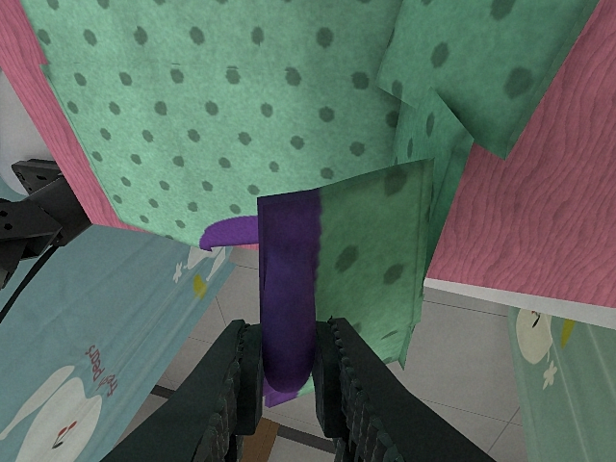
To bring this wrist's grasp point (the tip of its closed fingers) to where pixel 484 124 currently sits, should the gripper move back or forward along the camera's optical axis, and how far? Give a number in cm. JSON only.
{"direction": "forward", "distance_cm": 1.7}

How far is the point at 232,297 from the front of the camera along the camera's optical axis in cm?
183.4

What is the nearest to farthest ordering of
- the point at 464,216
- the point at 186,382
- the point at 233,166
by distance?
the point at 186,382
the point at 464,216
the point at 233,166

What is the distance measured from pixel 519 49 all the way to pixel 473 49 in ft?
0.056

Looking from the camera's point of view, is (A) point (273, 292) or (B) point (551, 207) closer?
(A) point (273, 292)

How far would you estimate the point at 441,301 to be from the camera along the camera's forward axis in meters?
1.382

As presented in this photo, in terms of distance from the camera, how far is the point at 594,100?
0.487 ft

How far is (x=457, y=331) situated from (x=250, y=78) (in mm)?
1533

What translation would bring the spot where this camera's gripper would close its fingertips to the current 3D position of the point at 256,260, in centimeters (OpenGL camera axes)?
(-23.5, -10.7, -148.6)

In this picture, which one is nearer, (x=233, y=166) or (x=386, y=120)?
(x=386, y=120)

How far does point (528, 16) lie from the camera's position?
96 millimetres

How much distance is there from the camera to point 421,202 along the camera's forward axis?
0.355 ft

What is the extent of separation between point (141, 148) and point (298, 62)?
13.2cm

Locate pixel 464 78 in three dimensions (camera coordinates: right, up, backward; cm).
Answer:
(5.4, 5.3, -11.6)

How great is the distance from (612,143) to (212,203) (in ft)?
0.763

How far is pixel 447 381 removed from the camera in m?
1.703

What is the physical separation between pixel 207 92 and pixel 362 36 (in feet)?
0.309

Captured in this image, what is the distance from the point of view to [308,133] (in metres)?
0.194

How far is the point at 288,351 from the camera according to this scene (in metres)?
0.076

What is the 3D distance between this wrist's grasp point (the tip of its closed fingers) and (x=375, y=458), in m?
0.047

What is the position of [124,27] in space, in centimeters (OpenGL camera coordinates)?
(-10.2, 11.3, -18.8)

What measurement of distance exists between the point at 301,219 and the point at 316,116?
0.119 metres

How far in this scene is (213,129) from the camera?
0.212m

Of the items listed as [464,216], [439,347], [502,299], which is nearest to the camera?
[464,216]

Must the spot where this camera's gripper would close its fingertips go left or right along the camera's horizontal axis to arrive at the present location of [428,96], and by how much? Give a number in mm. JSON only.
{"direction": "right", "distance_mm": 52}

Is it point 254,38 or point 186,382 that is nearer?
point 186,382

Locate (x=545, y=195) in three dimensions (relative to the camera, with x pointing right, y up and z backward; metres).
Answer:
(0.126, 0.019, -0.180)
